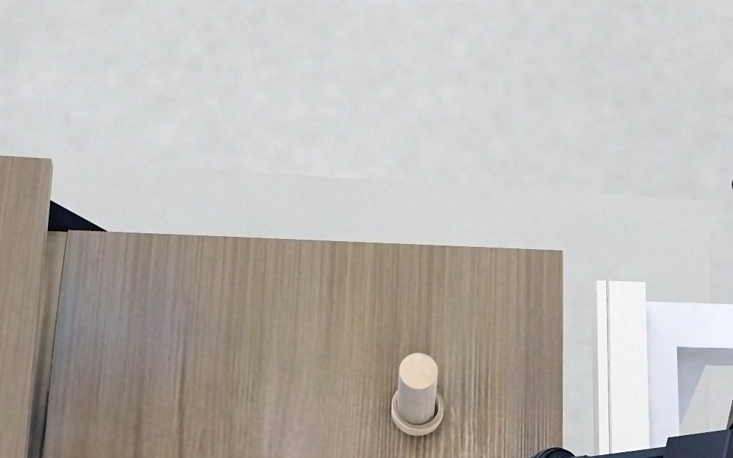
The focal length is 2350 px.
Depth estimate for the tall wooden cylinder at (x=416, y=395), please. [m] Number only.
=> 1.79
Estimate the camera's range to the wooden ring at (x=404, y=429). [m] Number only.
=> 1.85
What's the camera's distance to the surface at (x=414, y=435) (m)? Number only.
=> 1.86
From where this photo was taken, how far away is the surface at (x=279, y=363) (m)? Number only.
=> 1.88
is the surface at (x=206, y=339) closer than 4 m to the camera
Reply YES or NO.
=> YES
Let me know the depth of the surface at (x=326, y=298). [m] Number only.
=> 1.91
